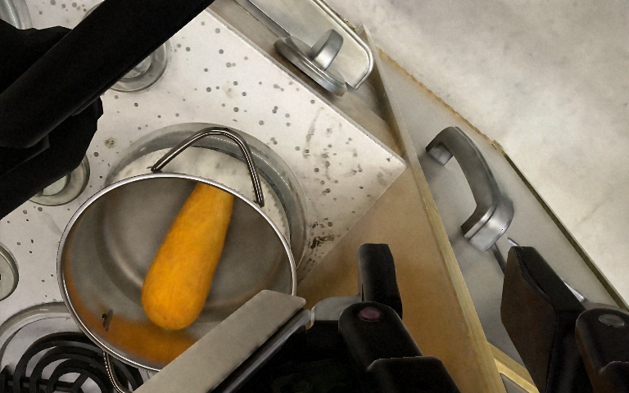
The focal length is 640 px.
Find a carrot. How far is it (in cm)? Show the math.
Position in the image: (175, 289)
Opposite edges: (158, 246), (216, 268)
Size in pixels = sqrt((216 - 158)^2 + (268 - 246)^2) = 62 px
Real size ≈ 3.6 cm
Distance from the camera = focal length * real size / size in pixels = 640 * 3.6 / 62 = 37.2 cm
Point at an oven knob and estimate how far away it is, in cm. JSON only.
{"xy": [327, 44], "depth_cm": 40.8}
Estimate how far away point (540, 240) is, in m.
0.555
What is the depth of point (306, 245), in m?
0.423
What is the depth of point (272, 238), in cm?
40.3
